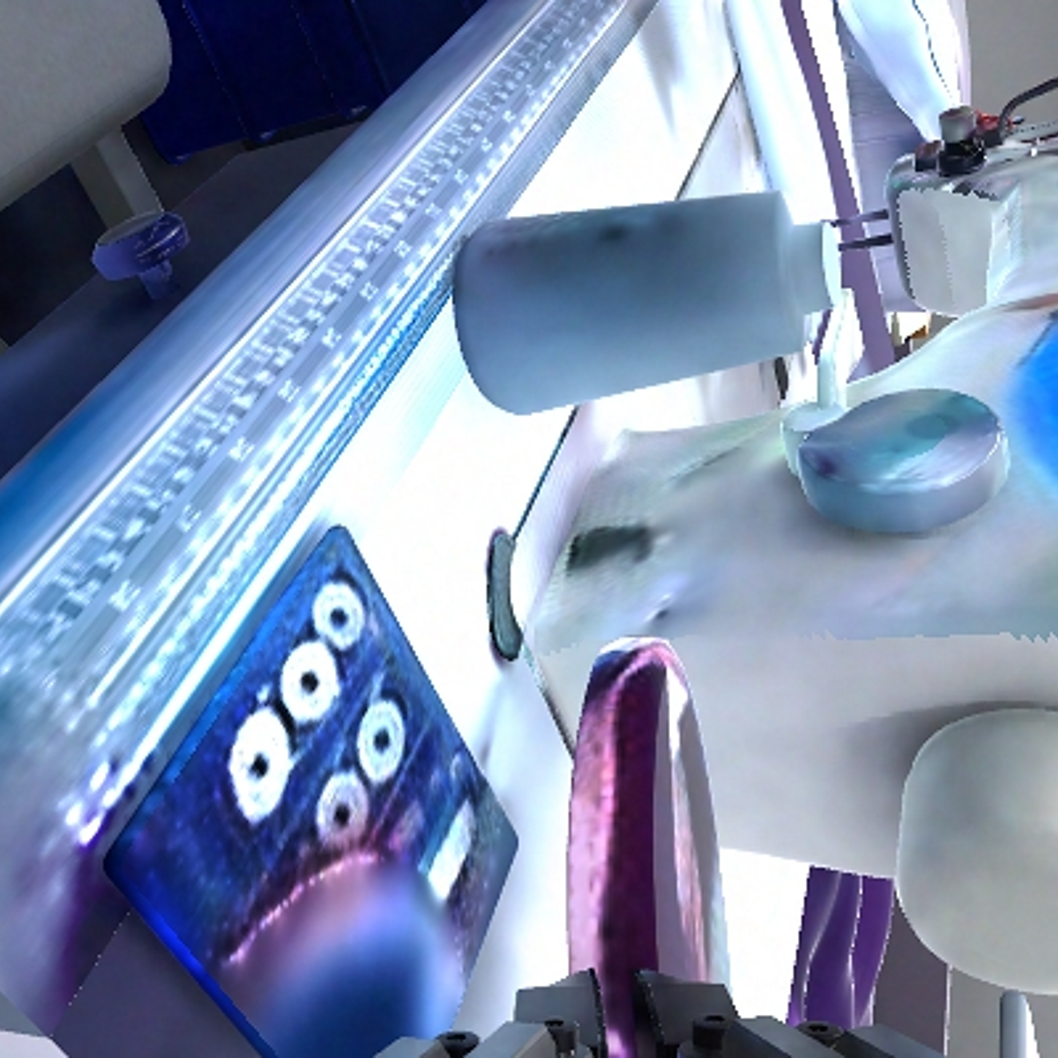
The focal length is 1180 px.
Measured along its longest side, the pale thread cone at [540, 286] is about 11 cm.
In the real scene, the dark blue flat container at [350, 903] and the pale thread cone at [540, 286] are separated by 18 cm, point to point.
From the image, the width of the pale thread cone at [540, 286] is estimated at 5 cm.
